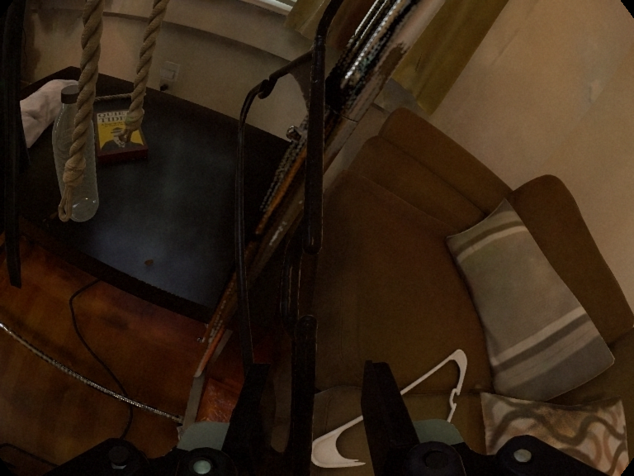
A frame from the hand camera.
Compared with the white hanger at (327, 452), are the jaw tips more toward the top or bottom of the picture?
The jaw tips are closer to the top edge than the white hanger at (327, 452).
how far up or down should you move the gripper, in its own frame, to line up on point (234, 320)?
The gripper's vertical error to point (234, 320), expressed in its own frame, is 10.3 cm down.
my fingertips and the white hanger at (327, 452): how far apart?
29.0 cm away.
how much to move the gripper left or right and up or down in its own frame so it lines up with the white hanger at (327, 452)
The gripper should go 1.2 cm to the right and 24.9 cm down.
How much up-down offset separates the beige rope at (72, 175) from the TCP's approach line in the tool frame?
About 8.4 cm up.
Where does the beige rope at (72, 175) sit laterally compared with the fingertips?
About 16.1 cm to the left, I think.
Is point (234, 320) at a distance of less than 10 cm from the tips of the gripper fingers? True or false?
False.
